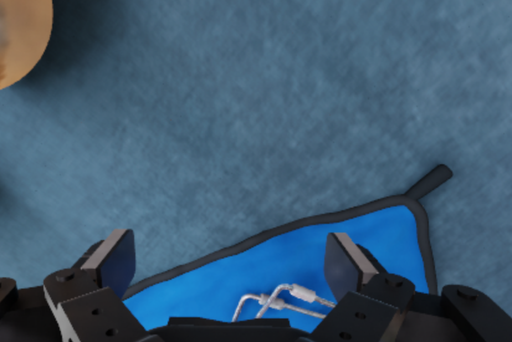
Q: Give the distance from the end effector fingertips to the wire stand at pixel x=269, y=300. (in metres) Digits only.
A: 0.124
Q: What horizontal-and-vertical displacement aligns the gripper with the spot at pixel x=424, y=179? (in metres) Digits only. Positive means right and down.
A: +0.137, -0.008
Q: From what the wrist cam shows, up or down to be dead-on the spot at pixel x=269, y=316?
A: down
Q: Tell the distance of the fingers tips to the spot at pixel x=428, y=248. (in metres) Digits only.
A: 0.185
